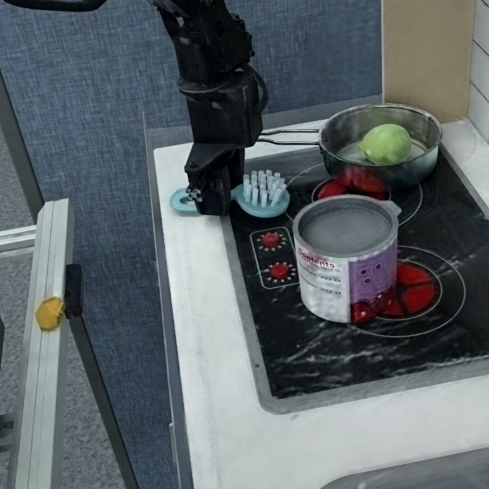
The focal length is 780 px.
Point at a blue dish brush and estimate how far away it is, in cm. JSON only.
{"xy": [255, 193], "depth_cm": 58.2}
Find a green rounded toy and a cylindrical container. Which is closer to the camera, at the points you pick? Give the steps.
Green rounded toy: pixel (397, 142), depth: about 60.7 cm
Cylindrical container: pixel (318, 277), depth: about 47.9 cm
Comparison: 47.9 < 60.7
Closer: cylindrical container
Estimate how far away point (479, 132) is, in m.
0.663
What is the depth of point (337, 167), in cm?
60.6
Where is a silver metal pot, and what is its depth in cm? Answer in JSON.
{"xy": [347, 168], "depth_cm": 59.9}
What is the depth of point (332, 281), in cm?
47.5
